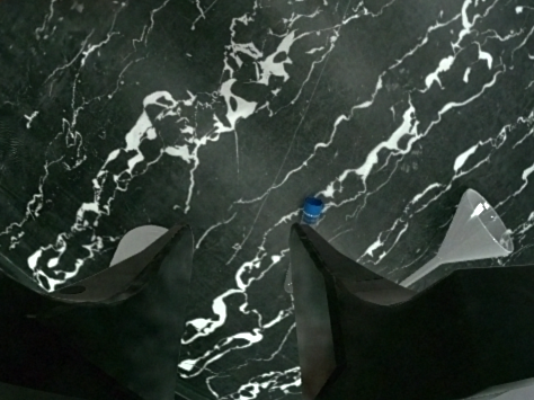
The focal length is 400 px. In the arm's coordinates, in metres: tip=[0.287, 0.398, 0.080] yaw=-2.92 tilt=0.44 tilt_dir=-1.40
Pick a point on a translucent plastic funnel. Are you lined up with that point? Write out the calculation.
Translucent plastic funnel: pixel (469, 223)
Spot straight below the gripper: (242, 115)
Offset right in the picture ≈ 0.162 m
Offset up in the picture ≈ -0.061 m
Picture right, in the arm's axes = (cos(yaw), sin(yaw)) = (cos(-2.92), sin(-2.92)) = (-0.976, -0.220)
Picture up, in the arm's axes = (-sin(yaw), cos(yaw)) = (0.220, -0.976)
Move = offset right * picture right + offset up * picture up = 0.162 * (-0.976, -0.220) + (-0.061) * (0.220, -0.976) = (-0.172, 0.024) m
Target = tip + move = (0.287, 0.398) + (-0.172, 0.024) = (0.115, 0.422) m
Length of the move = sqrt((-0.172)^2 + 0.024^2) = 0.174 m
Lined up (within 0.02 m)? 0.174 >= 0.02, so no
